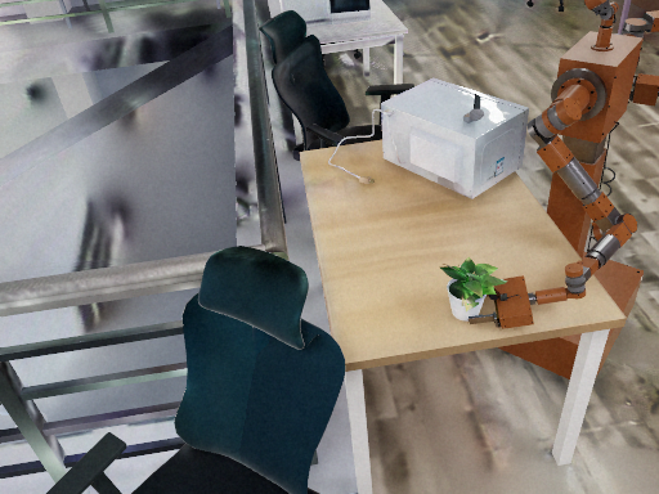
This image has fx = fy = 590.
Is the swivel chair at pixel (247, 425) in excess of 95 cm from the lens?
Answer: yes
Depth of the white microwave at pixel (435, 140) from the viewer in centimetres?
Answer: 211 cm
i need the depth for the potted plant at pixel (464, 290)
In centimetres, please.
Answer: 159 cm
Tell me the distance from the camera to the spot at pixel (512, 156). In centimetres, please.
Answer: 219 cm
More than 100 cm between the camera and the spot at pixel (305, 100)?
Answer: yes
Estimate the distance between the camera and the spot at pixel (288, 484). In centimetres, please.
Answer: 155 cm
